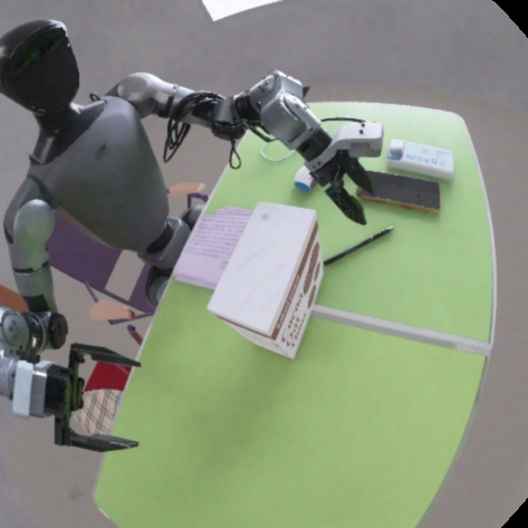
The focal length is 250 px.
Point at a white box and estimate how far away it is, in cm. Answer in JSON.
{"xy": [258, 289], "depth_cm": 24.1}
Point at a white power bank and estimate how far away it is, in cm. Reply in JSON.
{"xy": [411, 155], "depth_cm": 39.3}
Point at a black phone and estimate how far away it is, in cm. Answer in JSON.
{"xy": [393, 188], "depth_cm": 40.0}
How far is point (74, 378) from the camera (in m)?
0.215
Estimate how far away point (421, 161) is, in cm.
38.0
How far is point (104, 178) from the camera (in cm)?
32.3
